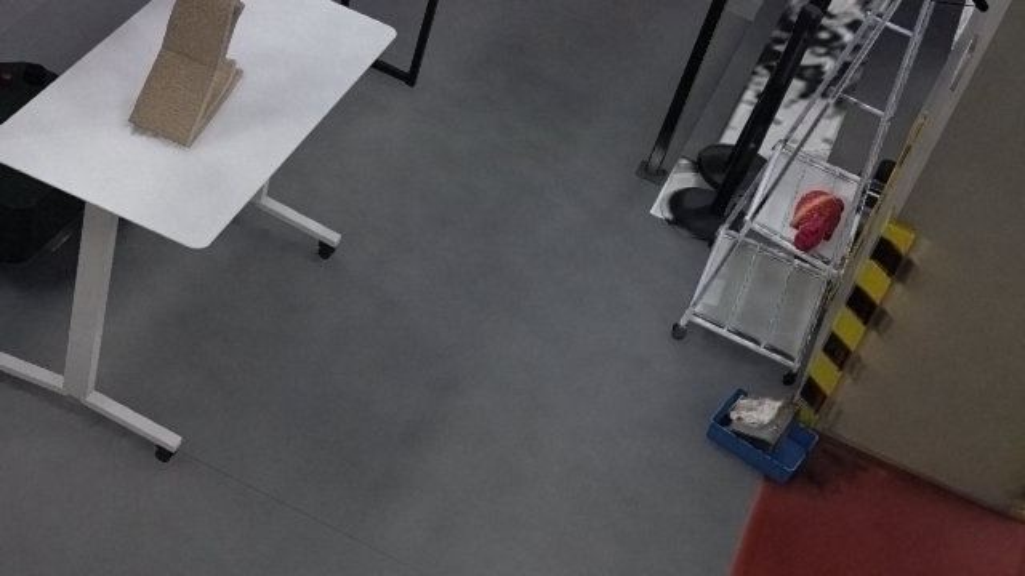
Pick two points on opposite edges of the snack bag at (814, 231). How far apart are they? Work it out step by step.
True span ~ 12.1 cm
Opposite edges: (794, 246), (827, 223)
Span in the image = sqrt((827 - 794)**2 + (246 - 223)**2) = 40 px
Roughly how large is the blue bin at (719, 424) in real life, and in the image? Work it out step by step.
True span ~ 29.5 cm
Opposite edges: (724, 401), (806, 454)
Span in the image = sqrt((806 - 724)**2 + (454 - 401)**2) = 98 px
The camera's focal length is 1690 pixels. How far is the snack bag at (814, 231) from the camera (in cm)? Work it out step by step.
Depth = focal length * true span / span in the image = 1690 * 12.1 / 40 = 511.2 cm
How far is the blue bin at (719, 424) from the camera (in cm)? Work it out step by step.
Depth = focal length * true span / span in the image = 1690 * 29.5 / 98 = 508.7 cm
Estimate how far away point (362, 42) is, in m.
4.68
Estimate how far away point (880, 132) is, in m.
4.75
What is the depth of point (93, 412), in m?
4.47
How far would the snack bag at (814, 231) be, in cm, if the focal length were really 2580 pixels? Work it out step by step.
Depth = focal length * true span / span in the image = 2580 * 12.1 / 40 = 780.5 cm
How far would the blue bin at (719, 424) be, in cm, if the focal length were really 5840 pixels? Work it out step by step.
Depth = focal length * true span / span in the image = 5840 * 29.5 / 98 = 1758.0 cm
